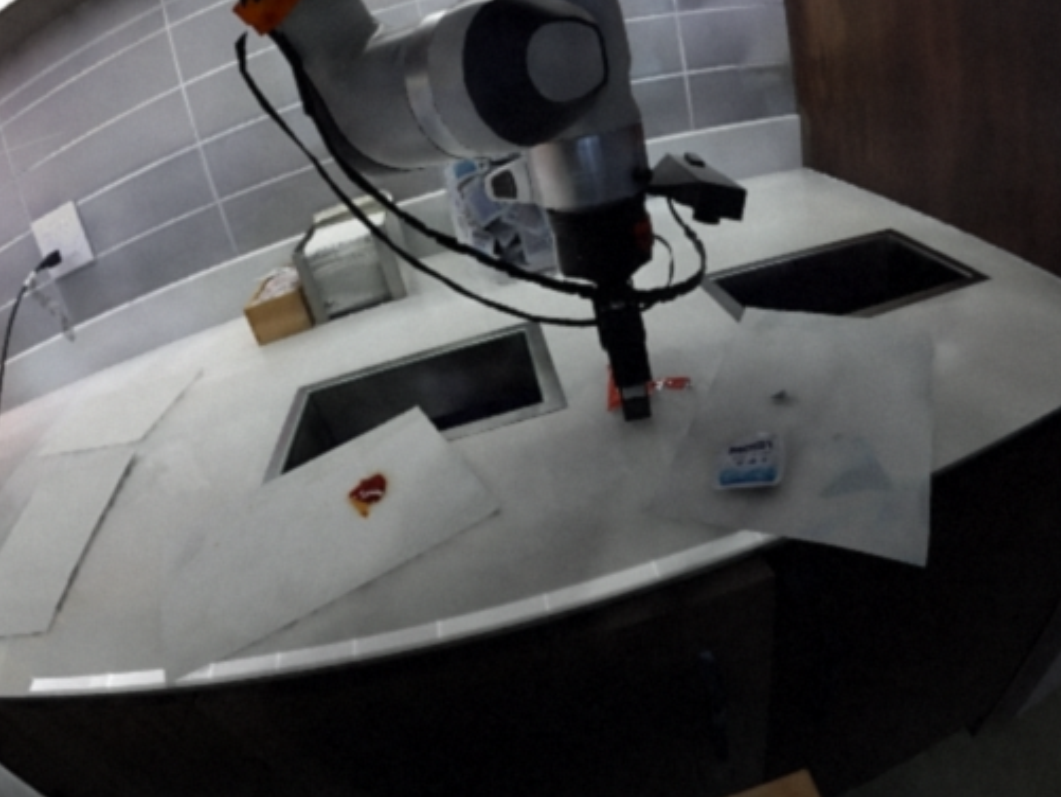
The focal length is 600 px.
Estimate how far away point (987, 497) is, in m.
0.41
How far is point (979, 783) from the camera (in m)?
0.75
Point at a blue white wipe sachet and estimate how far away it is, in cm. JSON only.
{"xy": [733, 471], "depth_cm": 38.6}
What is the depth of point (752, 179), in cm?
101.7
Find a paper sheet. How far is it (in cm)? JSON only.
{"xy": [862, 477], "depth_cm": 36.3}
